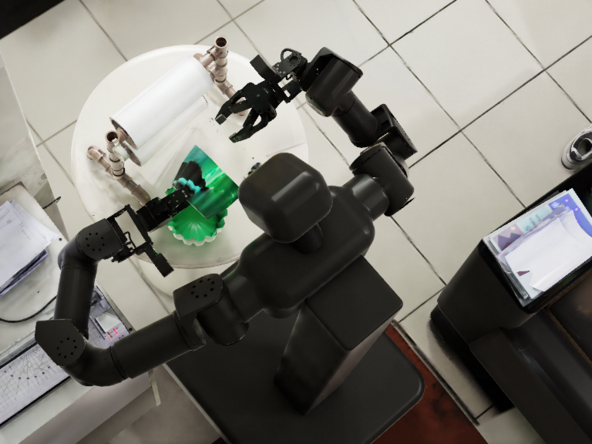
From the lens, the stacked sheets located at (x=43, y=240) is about 2.58 metres away.
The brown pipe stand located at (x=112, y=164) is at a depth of 2.67 metres.
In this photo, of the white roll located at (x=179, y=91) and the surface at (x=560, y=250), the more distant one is the surface at (x=560, y=250).
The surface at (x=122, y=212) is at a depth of 2.49 metres.
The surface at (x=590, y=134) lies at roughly 3.86 metres from the camera.
